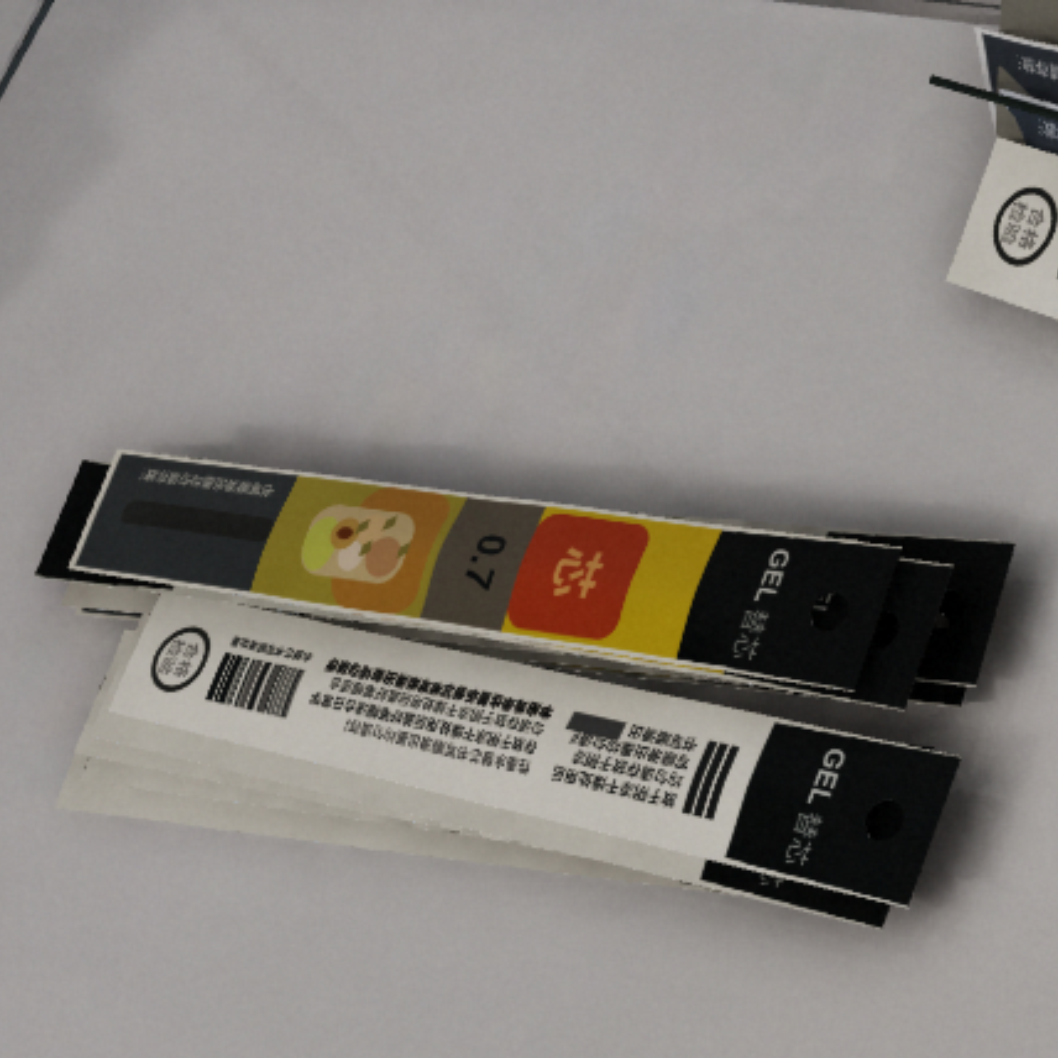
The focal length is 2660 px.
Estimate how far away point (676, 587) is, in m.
0.451
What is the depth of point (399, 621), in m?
0.478
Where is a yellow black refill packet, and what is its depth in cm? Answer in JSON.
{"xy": [475, 574], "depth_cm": 47.0}
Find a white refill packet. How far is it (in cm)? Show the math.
Pixel: (241, 653)
Edge pixels: (518, 812), (548, 670)
Apparent size = √((548 - 518)² + (812 - 670)²) = 145 px
True size ≈ 2.6 cm
Depth = focal length × true size / apparent size = 2660 × 2.6 / 145 = 47.7 cm
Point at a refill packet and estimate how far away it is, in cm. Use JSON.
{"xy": [503, 854], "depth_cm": 46.3}
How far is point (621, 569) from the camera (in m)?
0.457
